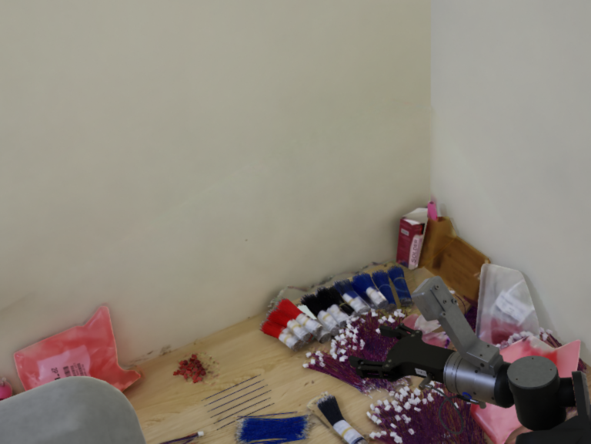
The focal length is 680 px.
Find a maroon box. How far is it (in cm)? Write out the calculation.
Location: (407, 253)
Endpoints: (404, 266), (412, 220)
Apparent size = sqrt((412 - 404)**2 + (266 - 220)**2) = 47 px
Real size ~ 10.9 cm
Depth = focal length * real size / apparent size = 680 * 10.9 / 47 = 157.7 cm
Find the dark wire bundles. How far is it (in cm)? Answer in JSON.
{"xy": [345, 287], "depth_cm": 146.2}
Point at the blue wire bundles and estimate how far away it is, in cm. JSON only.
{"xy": [382, 278], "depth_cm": 149.2}
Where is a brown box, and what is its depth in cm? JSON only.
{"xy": [445, 230], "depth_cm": 149.6}
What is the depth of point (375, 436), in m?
1.167
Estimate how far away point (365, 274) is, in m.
1.485
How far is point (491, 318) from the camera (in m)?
1.320
